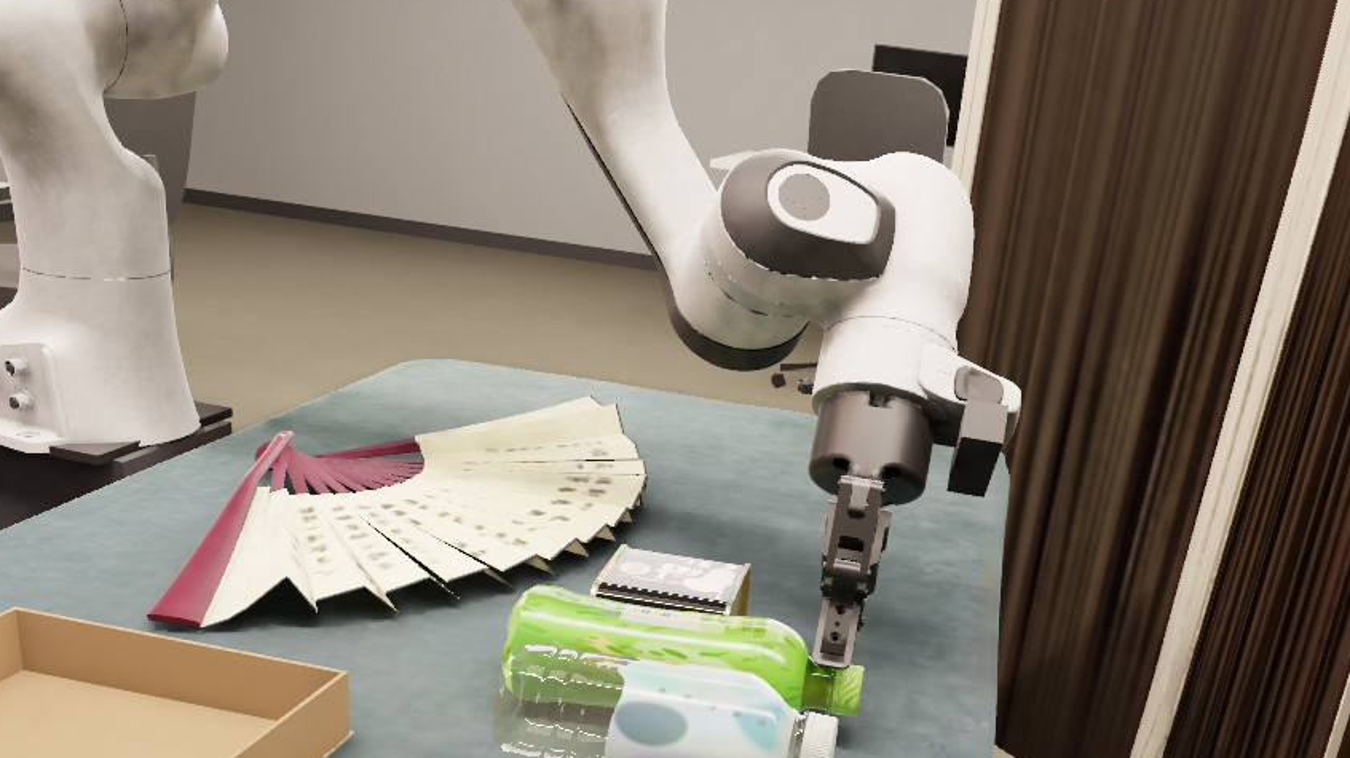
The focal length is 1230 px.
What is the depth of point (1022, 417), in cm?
161.9
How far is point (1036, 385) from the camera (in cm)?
159.4
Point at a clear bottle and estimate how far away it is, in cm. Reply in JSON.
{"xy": [618, 728], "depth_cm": 63.4}
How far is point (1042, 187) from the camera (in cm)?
154.2
